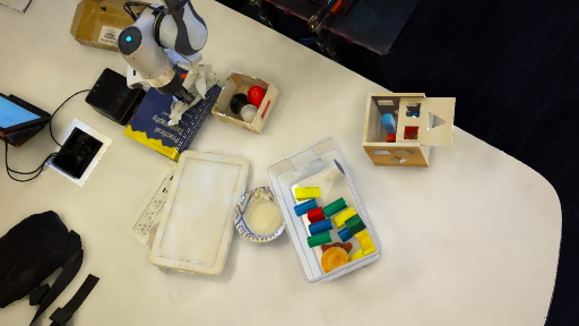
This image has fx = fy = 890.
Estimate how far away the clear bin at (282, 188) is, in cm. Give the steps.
Real size ≈ 20.0 cm
Edge pixels: (285, 226), (360, 195)
Size in pixels = √((360 - 285)² + (226 - 195)²) = 81 px
Distance from the camera = focal length · real size / size in pixels = 890 · 20.0 / 81 = 219.8 cm
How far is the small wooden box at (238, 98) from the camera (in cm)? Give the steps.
Real size ≈ 14.6 cm
Edge pixels: (221, 90), (269, 113)
Size in pixels = √((269 - 221)² + (113 - 90)²) = 53 px
Distance from the camera = focal length · real size / size in pixels = 890 · 14.6 / 53 = 245.2 cm
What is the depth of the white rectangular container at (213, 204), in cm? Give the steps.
Real size ≈ 33.8 cm
Edge pixels: (183, 272), (216, 152)
Size in pixels = √((216 - 183)² + (272 - 152)²) = 124 px
Distance from the camera = focal length · real size / size in pixels = 890 · 33.8 / 124 = 242.6 cm
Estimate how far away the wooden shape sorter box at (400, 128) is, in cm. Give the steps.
Real size ≈ 21.1 cm
Edge pixels: (364, 128), (452, 130)
Size in pixels = √((452 - 364)² + (130 - 128)²) = 88 px
Distance from the camera = focal length · real size / size in pixels = 890 · 21.1 / 88 = 213.4 cm
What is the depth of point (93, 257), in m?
2.436
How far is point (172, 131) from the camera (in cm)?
244.9
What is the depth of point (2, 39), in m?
2.809
